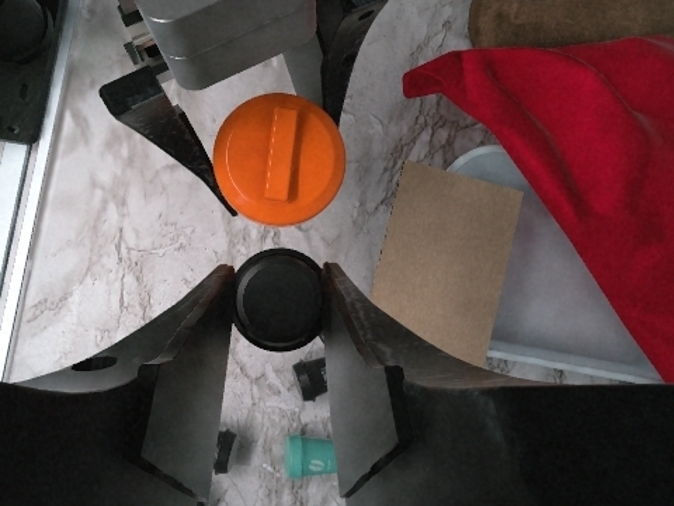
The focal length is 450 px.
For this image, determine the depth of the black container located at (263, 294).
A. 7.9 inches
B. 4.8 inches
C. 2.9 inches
B. 4.8 inches
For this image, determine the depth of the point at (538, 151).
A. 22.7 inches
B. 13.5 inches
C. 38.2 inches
B. 13.5 inches
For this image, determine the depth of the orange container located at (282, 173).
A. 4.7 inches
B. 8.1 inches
B. 8.1 inches
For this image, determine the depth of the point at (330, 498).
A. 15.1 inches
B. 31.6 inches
A. 15.1 inches
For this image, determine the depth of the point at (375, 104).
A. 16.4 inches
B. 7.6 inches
A. 16.4 inches
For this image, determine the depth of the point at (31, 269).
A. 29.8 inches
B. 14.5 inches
B. 14.5 inches
